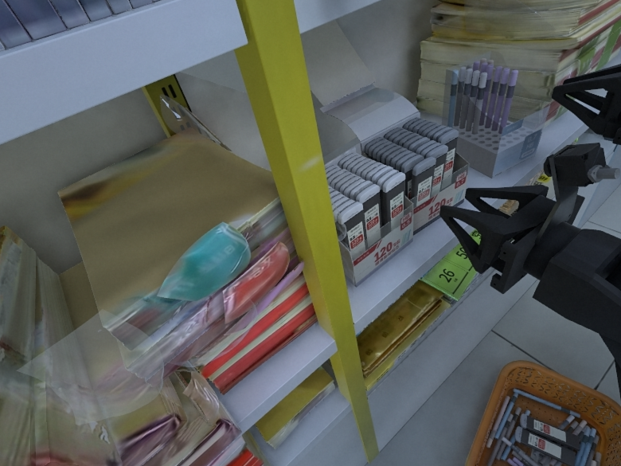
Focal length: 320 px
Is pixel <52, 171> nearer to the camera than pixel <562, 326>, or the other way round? Pixel <52, 171>
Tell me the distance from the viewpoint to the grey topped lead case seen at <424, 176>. 0.399 m
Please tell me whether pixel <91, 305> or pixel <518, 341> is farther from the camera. Pixel <518, 341>
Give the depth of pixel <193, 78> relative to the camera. 0.454 m
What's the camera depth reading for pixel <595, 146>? 0.234 m
